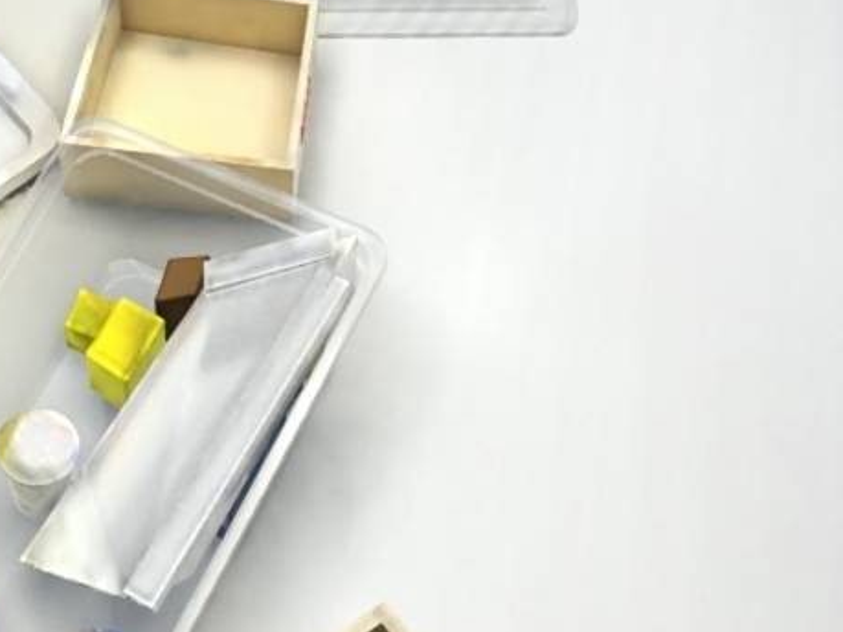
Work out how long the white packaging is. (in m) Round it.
In real life, the white packaging is about 0.2m long.
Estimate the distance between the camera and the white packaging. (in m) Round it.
The depth of the white packaging is 1.4m.
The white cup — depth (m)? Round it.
The distance between the lens and the white cup is 1.4m.
